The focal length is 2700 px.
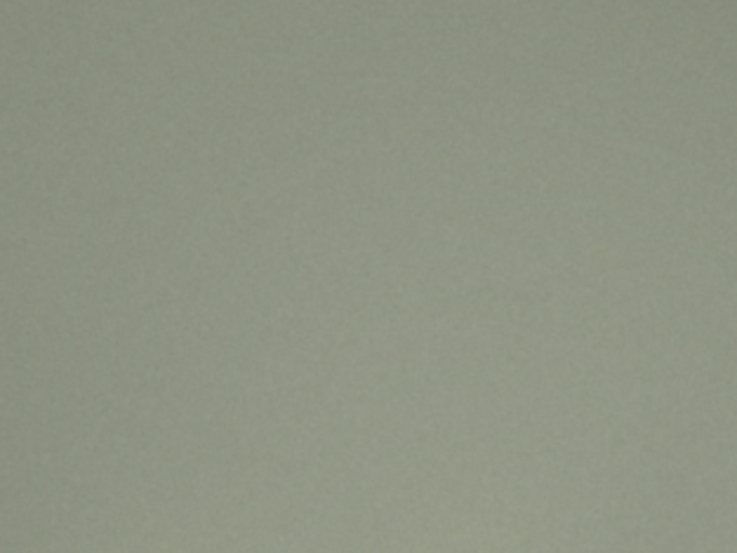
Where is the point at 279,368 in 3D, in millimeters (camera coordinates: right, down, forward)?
(-5, 6, 162)

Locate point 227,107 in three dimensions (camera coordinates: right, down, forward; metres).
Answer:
(-0.008, -0.010, 0.152)

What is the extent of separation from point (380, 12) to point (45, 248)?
23 millimetres

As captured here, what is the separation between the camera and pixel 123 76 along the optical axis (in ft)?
0.490

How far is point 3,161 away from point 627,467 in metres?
0.048

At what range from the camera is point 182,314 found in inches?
6.23

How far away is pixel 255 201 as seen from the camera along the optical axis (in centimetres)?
15.6

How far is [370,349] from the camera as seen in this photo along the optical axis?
6.45 inches

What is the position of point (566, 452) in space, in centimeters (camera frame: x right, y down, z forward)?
(1.3, 1.1, 17.3)

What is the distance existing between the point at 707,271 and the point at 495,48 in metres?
0.023

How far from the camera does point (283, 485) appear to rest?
6.57 inches

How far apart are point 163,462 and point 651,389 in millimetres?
32

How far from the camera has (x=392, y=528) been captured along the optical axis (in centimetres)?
17.1

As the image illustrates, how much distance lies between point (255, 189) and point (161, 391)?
0.014m

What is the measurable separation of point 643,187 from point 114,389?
0.113ft

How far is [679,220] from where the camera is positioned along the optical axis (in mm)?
166

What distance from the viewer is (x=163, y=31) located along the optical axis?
0.149 metres

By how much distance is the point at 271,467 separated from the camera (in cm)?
16.6
